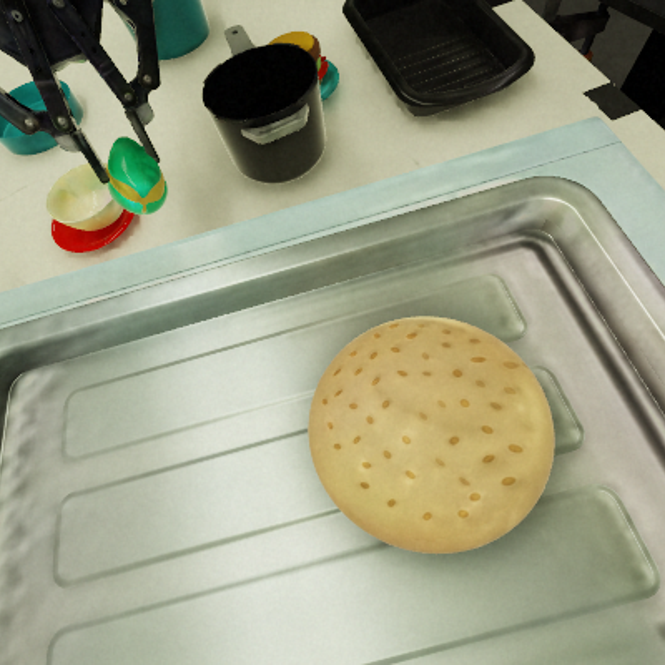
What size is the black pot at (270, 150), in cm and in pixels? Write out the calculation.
Actual size: about 13.6 cm
Edges: (255, 46), (273, 184)
Size in the image = sqrt((273 - 255)^2 + (184 - 46)^2) = 139 px
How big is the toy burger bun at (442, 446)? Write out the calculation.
Actual size: about 6.0 cm
Edges: (344, 348), (518, 522)
Size in the image = sqrt((518 - 344)^2 + (522 - 348)^2) = 246 px
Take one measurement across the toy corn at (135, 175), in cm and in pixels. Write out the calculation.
Actual size: about 4.2 cm
Edges: (112, 197), (154, 159)
Size in the image = sqrt((154 - 112)^2 + (197 - 159)^2) = 57 px
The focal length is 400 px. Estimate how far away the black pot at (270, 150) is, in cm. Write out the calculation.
Depth = focal length * actual size / size in the image = 400 * 13.6 / 139 = 39.1 cm
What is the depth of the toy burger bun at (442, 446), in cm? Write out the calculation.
Depth = focal length * actual size / size in the image = 400 * 6.0 / 246 = 9.8 cm
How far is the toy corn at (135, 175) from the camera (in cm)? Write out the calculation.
Depth = focal length * actual size / size in the image = 400 * 4.2 / 57 = 29.5 cm
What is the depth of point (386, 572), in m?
0.103
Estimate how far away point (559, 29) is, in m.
0.530
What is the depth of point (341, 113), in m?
0.465
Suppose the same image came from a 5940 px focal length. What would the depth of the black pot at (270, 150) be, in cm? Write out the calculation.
Depth = focal length * actual size / size in the image = 5940 * 13.6 / 139 = 581.2 cm
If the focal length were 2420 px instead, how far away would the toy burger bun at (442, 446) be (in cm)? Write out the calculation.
Depth = focal length * actual size / size in the image = 2420 * 6.0 / 246 = 59.0 cm
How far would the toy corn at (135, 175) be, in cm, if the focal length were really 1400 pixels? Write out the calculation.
Depth = focal length * actual size / size in the image = 1400 * 4.2 / 57 = 103.2 cm
